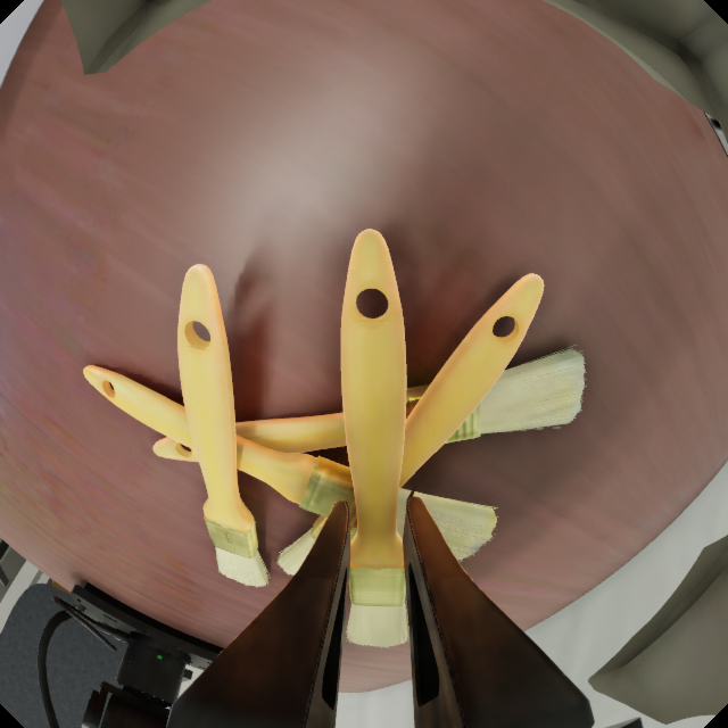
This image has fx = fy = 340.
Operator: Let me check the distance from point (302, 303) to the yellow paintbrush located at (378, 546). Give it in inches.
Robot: Approximately 3.2 in.
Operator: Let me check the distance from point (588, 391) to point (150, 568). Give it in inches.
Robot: Approximately 10.8 in.
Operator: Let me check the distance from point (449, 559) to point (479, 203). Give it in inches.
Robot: Approximately 3.8 in.
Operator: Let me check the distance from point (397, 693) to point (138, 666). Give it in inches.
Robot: Approximately 11.8 in.
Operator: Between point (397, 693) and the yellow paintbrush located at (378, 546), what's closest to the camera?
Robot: Should be the yellow paintbrush located at (378, 546).
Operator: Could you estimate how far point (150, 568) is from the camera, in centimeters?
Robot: Around 17.2 cm.
